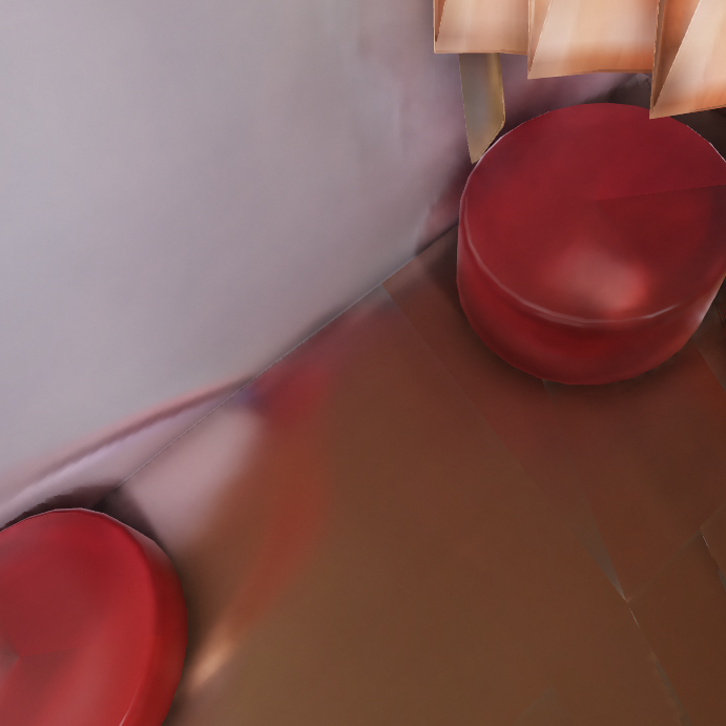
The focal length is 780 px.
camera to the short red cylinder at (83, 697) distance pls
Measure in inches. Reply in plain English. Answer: Maybe 3.9 in.
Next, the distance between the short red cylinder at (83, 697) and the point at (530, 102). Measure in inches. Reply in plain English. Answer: Approximately 4.2 in.
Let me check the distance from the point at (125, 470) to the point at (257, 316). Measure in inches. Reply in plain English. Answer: That's roughly 1.3 in.
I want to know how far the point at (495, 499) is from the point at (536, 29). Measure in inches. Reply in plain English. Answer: I get 2.8 in.
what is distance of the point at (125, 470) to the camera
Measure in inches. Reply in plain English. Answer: 4.8 in or so.
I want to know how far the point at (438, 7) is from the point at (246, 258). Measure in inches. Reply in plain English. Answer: The distance is about 1.9 in.
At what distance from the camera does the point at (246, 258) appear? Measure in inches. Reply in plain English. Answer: I'd estimate 4.2 in.
